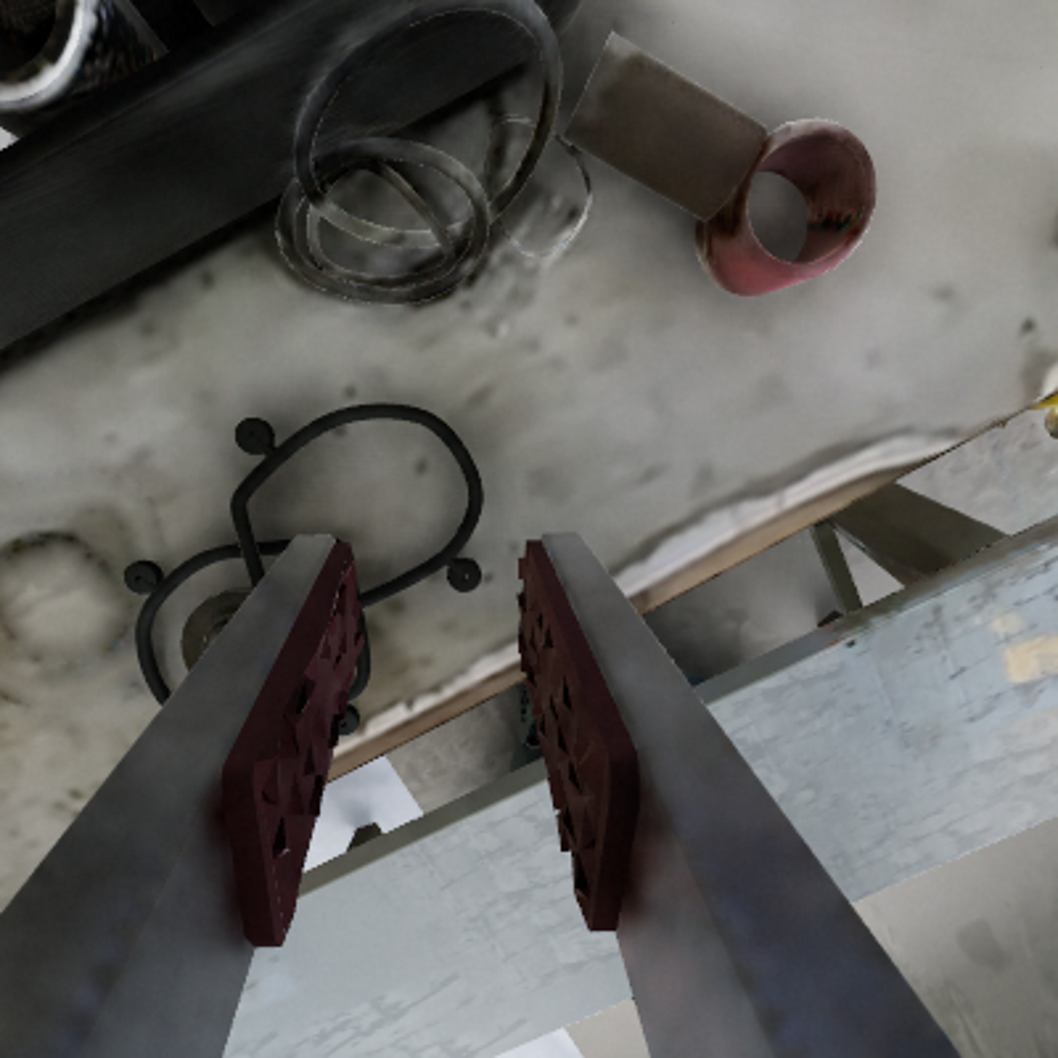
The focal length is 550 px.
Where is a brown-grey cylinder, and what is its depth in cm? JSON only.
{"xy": [670, 122], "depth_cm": 7.2}
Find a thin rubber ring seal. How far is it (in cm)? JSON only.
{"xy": [136, 572], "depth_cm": 9.3}
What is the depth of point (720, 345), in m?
0.09
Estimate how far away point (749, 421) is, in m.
0.09
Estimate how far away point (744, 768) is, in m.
0.03
